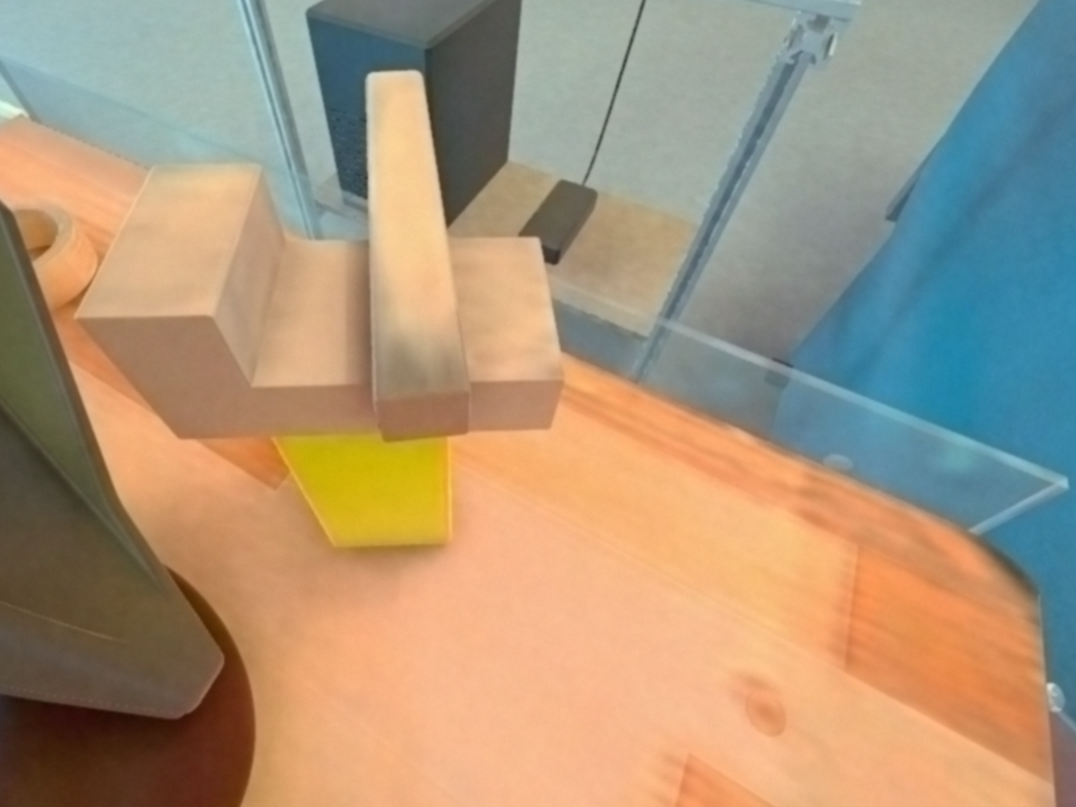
The real width of the long wooden stick at [400, 136] is roughly 10 mm.
Of the small wooden block at [222, 270] and the long wooden stick at [400, 136], the one in front from the camera's view is the small wooden block.
